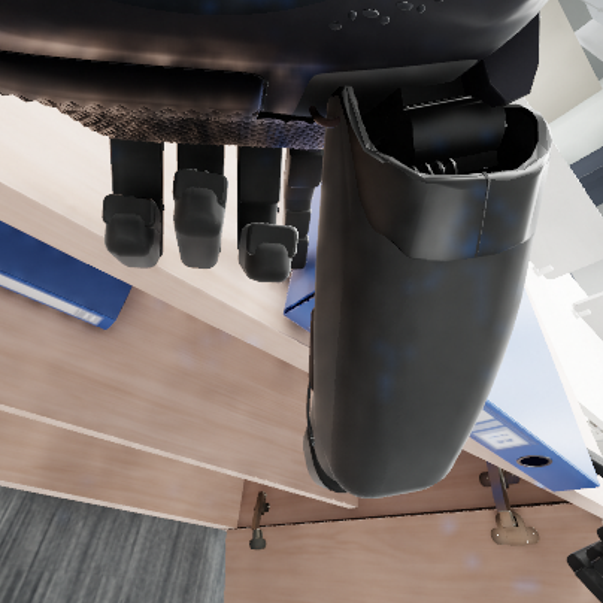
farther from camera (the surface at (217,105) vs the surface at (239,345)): surface at (239,345)
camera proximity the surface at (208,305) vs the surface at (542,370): surface at (208,305)
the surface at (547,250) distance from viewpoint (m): 1.54
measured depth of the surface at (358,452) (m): 0.06
